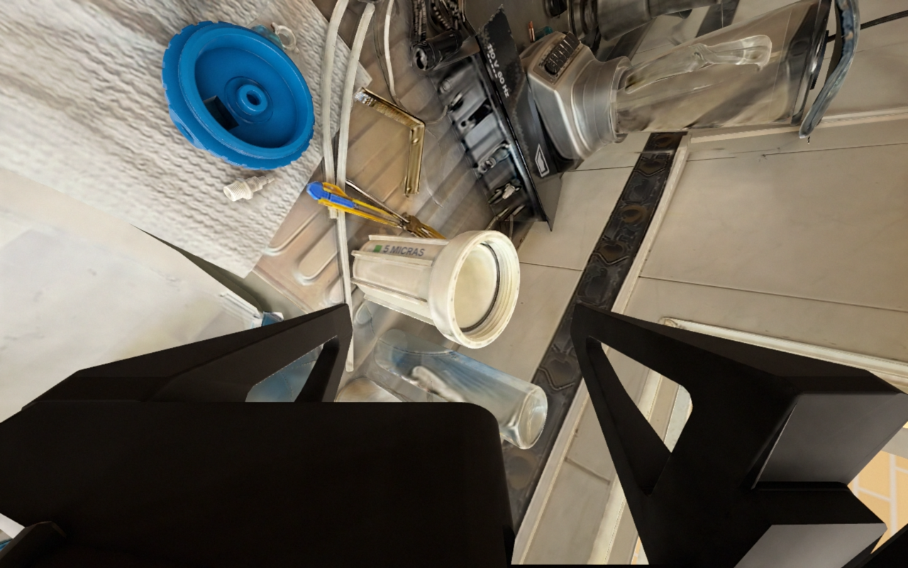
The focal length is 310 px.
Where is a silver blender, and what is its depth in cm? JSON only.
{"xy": [574, 134], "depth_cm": 52.0}
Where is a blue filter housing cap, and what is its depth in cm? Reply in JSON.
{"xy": [219, 62], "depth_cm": 24.6}
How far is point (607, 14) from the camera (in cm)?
66.2
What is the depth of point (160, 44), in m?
0.241
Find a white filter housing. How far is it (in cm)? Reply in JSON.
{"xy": [463, 276], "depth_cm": 37.0}
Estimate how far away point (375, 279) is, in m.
0.353
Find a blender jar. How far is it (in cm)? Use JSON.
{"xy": [655, 94], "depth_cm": 43.3}
